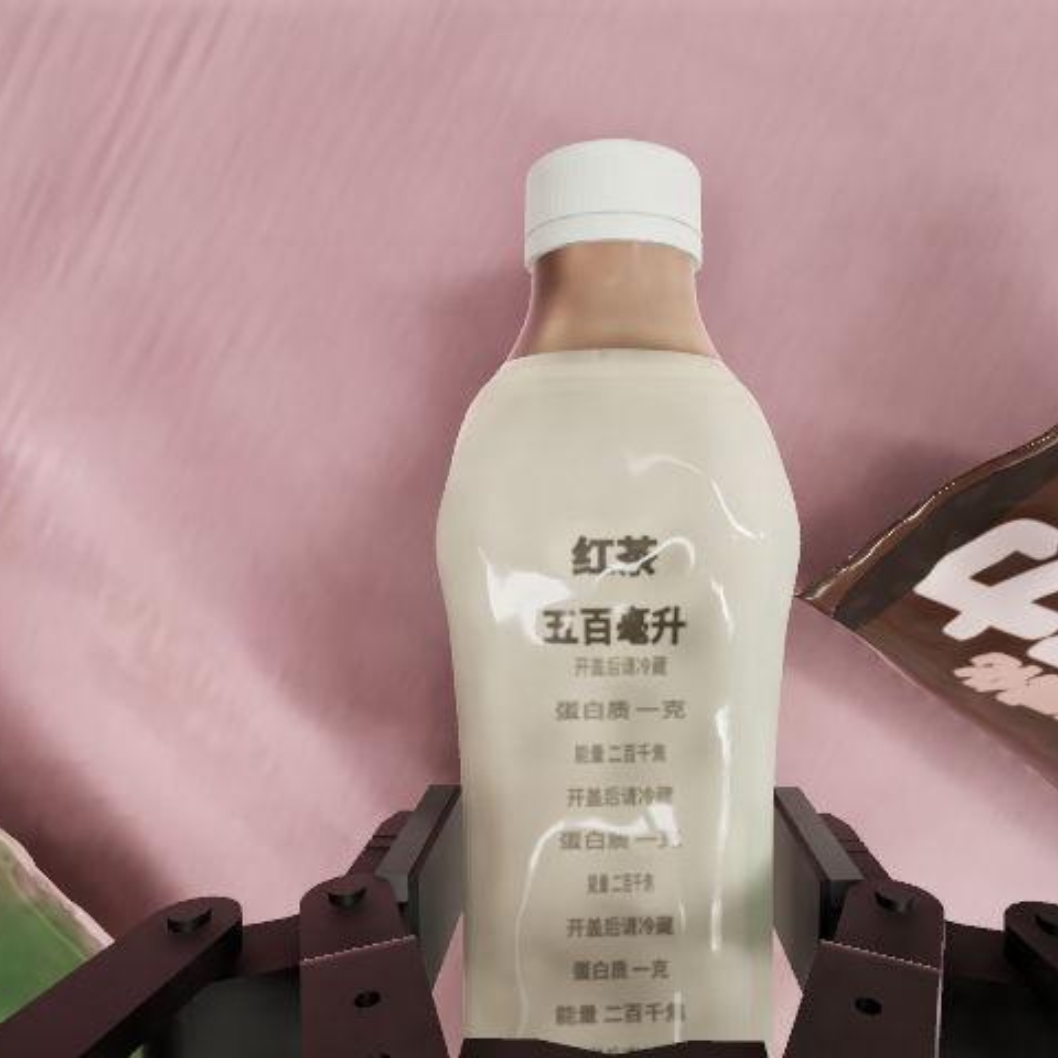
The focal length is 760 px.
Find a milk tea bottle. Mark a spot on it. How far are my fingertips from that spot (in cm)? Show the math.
Where the fingertips would meet: pixel (615, 840), depth ≈ 14.3 cm
Milk tea bottle: pixel (605, 446), depth ≈ 10.7 cm
Forward = object depth - fingertip depth = 10.7 - 14.3 = -3.6 cm
Right of the fingertips ≈ -0.2 cm
Down from the fingertips ≈ -7.1 cm
Total distance = sqrt(forward^2 + right^2 + down^2) = sqrt((-3.6)^2 + (-0.2)^2 + (-7.1)^2) = 8.0 cm
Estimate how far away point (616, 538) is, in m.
0.106
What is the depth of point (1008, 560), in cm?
13.6
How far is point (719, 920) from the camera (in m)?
0.112
